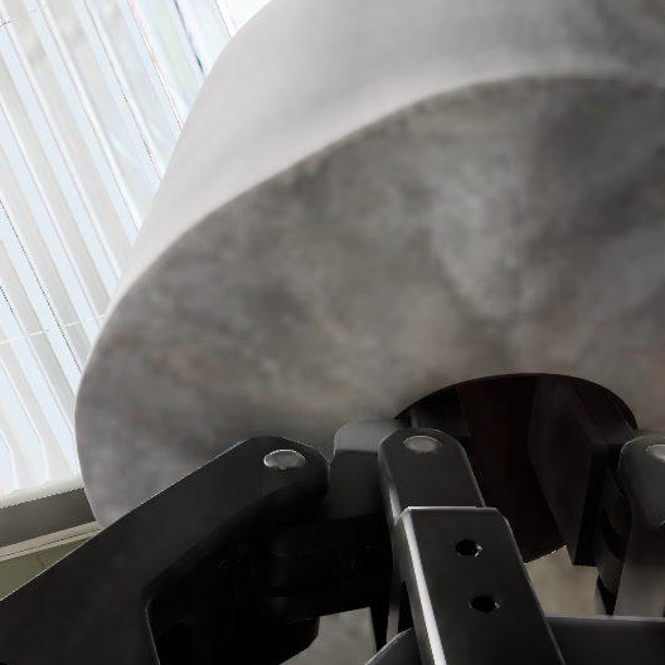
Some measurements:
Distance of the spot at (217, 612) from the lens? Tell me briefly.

The spot at (217, 612) sits about 12.1 cm away.

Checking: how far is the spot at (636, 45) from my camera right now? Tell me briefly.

Roughly 12.9 cm from the viewpoint.

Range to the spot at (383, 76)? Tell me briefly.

Estimated at 13.2 cm.

